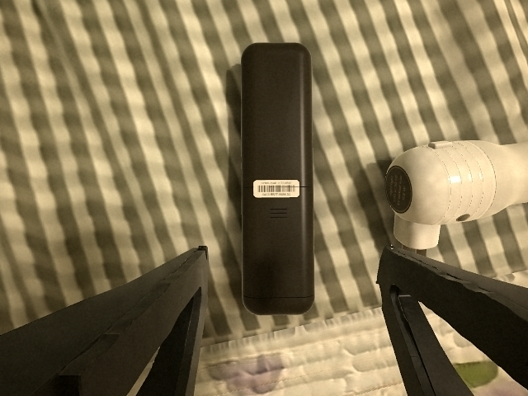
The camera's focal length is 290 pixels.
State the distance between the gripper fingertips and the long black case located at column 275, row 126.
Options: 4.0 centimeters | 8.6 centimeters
8.6 centimeters

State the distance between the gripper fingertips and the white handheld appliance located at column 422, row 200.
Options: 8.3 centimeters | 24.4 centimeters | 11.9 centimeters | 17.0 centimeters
8.3 centimeters

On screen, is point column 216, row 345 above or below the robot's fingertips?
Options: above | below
below

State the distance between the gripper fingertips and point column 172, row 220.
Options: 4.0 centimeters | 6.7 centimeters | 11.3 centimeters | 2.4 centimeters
11.3 centimeters

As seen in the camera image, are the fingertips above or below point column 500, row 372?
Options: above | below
above

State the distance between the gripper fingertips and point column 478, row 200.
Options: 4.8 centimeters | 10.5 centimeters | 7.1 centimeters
10.5 centimeters

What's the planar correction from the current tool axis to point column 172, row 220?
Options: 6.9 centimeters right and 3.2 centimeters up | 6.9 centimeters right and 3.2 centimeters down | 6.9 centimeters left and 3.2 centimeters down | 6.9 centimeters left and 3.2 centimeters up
6.9 centimeters left and 3.2 centimeters down

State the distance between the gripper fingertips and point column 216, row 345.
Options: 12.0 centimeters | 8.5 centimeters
12.0 centimeters

